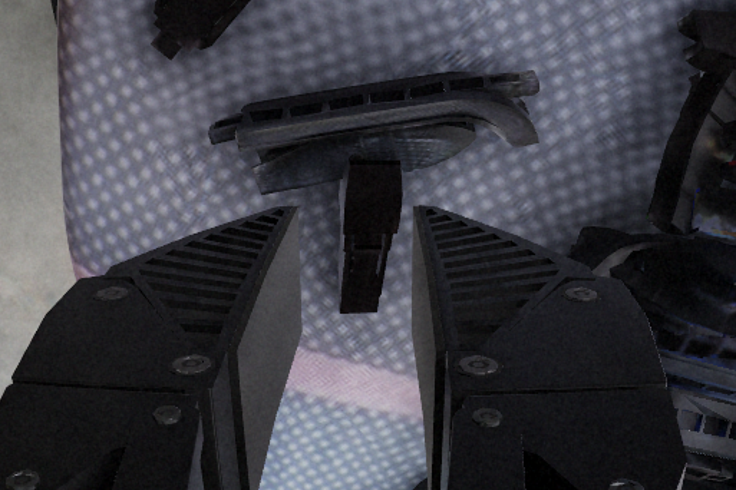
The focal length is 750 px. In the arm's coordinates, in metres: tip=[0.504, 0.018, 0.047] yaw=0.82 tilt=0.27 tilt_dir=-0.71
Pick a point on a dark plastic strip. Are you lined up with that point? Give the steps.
Dark plastic strip: pixel (399, 98)
Where the gripper would land: (358, 204)
Gap right in the picture ≈ 0.010 m
Gap up in the picture ≈ 0.022 m
Picture right, in the arm's axes = (cos(yaw), sin(yaw)) = (cos(0.82), sin(0.82)) = (0.682, 0.731)
Picture up, in the arm's axes = (-sin(yaw), cos(yaw)) = (-0.731, 0.682)
Move = gap right · picture right + gap up · picture up = 0.010 · (0.682, 0.731) + 0.022 · (-0.731, 0.682) = (-0.009, 0.022) m
Target = tip + move = (0.504, 0.018) + (-0.009, 0.022) = (0.495, 0.040) m
Length of the move = √((-0.009)² + 0.022²) = 0.024 m
Lined up (within 0.02 m)? 0.024 ≥ 0.02, so no
